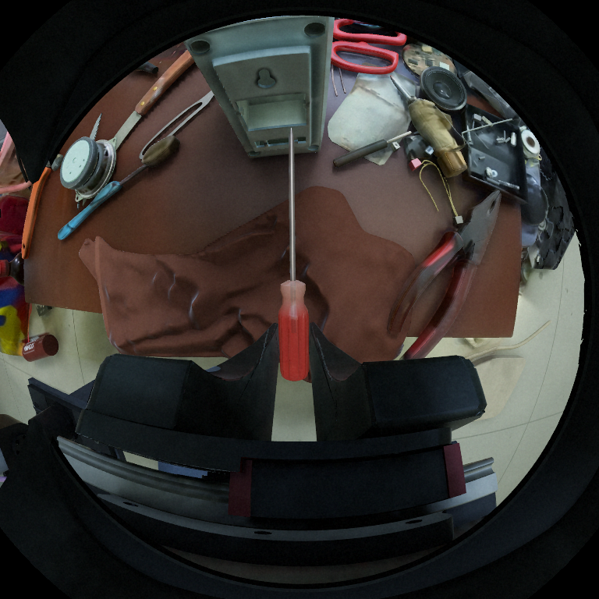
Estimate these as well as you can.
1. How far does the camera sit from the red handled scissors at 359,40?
179 mm
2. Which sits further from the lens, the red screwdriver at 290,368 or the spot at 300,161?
The spot at 300,161
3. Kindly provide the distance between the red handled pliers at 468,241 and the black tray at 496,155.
125 mm
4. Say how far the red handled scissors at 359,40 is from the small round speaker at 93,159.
319 mm
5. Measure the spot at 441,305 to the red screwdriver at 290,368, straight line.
164 mm
